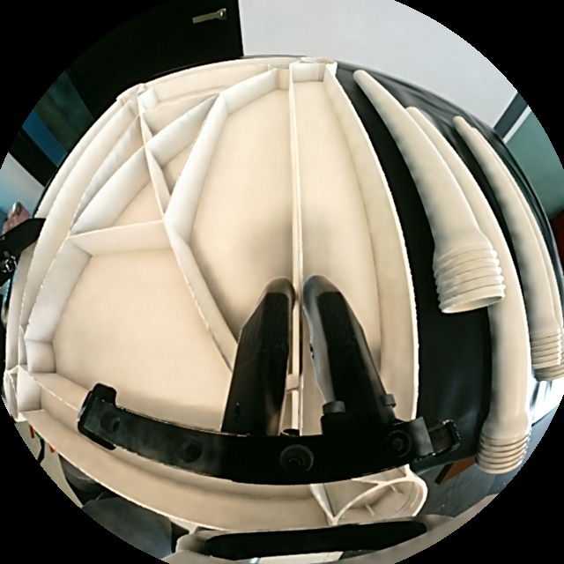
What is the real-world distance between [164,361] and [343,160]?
211 millimetres

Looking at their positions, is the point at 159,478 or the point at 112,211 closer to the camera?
the point at 159,478

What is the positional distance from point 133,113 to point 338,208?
0.36m

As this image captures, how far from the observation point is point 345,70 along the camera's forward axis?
264 mm

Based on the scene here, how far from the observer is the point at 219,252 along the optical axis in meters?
0.13

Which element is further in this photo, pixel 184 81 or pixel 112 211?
pixel 184 81

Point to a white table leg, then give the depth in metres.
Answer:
(500, 196), 0.146 metres

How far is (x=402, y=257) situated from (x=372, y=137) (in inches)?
6.95

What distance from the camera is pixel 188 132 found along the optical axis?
15.7 cm

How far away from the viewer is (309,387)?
0.359ft

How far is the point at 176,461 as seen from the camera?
0.080 ft

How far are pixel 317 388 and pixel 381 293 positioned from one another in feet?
0.23

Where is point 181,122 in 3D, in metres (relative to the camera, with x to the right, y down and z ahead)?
(-0.095, -0.152, 0.142)

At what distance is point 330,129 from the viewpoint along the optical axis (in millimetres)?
176

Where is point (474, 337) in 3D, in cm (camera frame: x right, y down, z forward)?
(16.1, 4.6, 11.8)

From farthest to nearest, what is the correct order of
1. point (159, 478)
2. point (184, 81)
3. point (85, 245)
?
point (184, 81) → point (85, 245) → point (159, 478)

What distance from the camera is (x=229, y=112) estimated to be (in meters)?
0.18

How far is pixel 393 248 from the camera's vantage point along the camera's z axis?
0.344 ft
